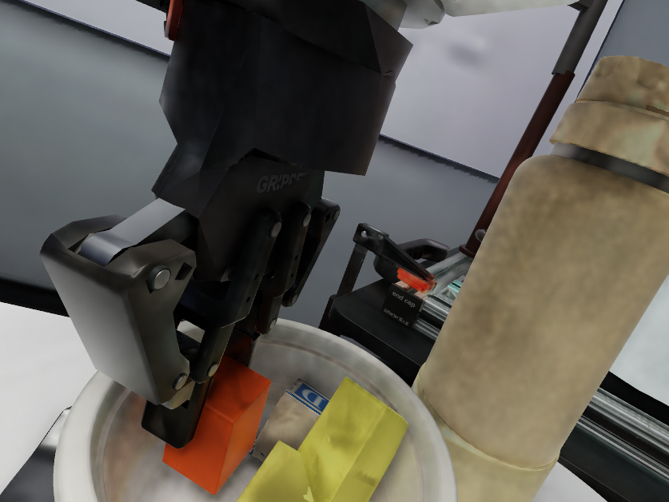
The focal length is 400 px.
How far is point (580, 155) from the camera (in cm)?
19.6
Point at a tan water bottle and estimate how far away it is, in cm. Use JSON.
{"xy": [561, 297], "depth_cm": 18.9}
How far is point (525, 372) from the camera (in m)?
0.199
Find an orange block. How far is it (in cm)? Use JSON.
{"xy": [210, 447], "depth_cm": 16.1}
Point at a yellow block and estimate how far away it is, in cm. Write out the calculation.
Pixel: (333, 442)
Endpoints: (303, 439), (378, 483)
Size in the image = sqrt((378 - 303)**2 + (483 - 439)**2) = 87 px
Real size ~ 4.1 cm
Distance from the camera = focal length * real size / size in the image = 400 * 4.1 / 87 = 18.9 cm
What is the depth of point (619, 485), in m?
0.298
